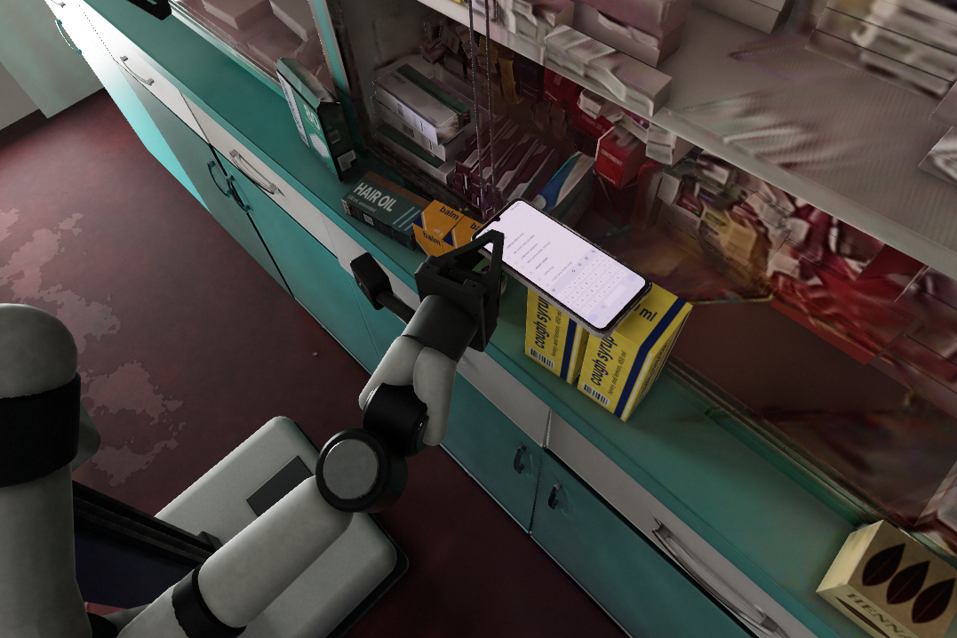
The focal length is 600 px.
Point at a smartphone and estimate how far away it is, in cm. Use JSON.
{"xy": [602, 308], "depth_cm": 53.4}
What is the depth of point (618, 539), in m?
0.893
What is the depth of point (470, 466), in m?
1.429
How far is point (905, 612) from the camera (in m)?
0.502
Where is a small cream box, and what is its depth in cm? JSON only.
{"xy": [872, 591], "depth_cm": 51.3}
